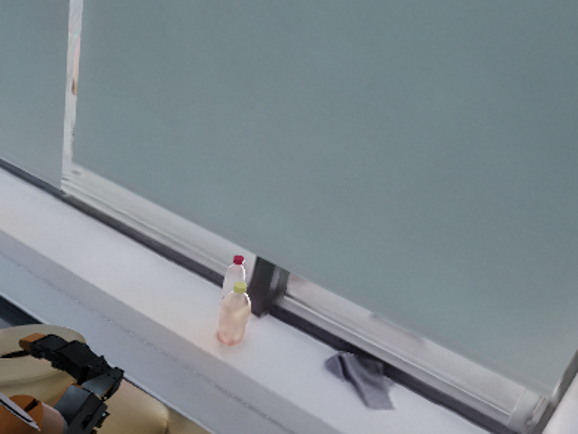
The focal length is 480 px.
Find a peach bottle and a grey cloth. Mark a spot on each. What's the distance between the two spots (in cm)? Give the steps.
Peach bottle: pixel (239, 317), depth ≈ 135.8 cm
Grey cloth: pixel (379, 396), depth ≈ 139.0 cm
Difference across the image ≈ 46.5 cm
Depth difference = 139.0 - 135.8 = 3.2 cm
Total distance = sqrt(difference across the image^2 + depth difference^2) = sqrt(46.5^2 + 3.2^2) = 46.6 cm
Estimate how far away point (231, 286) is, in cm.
146.5
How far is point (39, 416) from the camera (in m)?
0.50
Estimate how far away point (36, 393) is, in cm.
94.5
